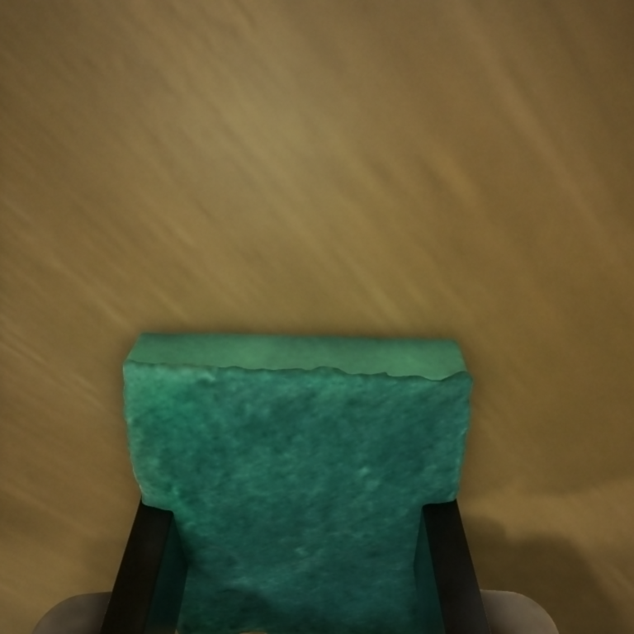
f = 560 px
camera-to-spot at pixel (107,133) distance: 8.3cm.
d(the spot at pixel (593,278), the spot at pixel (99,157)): 8.4cm.
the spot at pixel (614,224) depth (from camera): 9.2cm.
